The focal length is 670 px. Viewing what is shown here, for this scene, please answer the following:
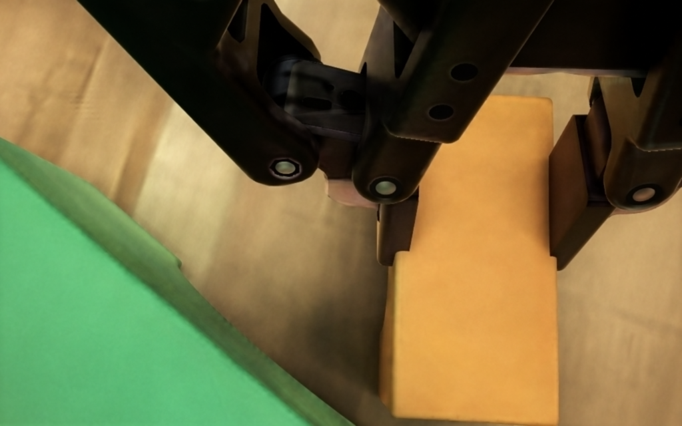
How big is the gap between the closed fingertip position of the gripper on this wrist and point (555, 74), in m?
0.066

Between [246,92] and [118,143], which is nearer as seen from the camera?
[246,92]

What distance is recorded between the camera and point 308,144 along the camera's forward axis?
4.51 inches

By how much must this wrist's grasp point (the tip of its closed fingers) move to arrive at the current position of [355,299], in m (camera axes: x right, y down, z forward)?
(-0.027, 0.019, 0.021)

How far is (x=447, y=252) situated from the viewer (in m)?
0.154

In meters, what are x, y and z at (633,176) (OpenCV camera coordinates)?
(0.052, -0.007, 0.119)

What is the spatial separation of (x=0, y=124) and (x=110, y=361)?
116 mm

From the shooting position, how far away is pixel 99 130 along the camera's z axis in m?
0.197

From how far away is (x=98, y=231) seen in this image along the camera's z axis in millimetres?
129

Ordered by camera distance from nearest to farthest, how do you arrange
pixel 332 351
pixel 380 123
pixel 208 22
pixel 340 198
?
pixel 208 22 < pixel 380 123 < pixel 340 198 < pixel 332 351

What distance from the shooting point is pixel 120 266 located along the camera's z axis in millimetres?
115

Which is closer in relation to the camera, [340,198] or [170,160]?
[340,198]

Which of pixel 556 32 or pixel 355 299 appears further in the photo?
pixel 355 299

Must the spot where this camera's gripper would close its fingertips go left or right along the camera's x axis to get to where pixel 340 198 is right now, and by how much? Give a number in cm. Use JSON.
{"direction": "left", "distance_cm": 3.2}

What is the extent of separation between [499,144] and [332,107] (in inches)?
2.14

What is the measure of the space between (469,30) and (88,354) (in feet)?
0.264

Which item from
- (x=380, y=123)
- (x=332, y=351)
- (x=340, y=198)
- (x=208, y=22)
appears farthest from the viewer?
(x=332, y=351)

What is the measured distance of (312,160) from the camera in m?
0.117

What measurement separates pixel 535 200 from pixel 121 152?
0.385ft

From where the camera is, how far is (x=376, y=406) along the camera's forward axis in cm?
18.7

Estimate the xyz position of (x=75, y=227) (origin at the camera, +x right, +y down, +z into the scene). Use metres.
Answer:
(-0.046, 0.003, 0.116)

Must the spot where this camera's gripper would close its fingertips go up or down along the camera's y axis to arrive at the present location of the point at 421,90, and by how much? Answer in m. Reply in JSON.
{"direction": "up", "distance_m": 0.022}

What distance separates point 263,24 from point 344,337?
0.100 m

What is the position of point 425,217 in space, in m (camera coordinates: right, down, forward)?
(0.020, 0.001, 0.155)

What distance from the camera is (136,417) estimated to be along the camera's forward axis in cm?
11.1

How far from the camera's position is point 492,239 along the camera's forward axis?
15.5 cm

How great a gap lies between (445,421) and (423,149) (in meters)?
0.102
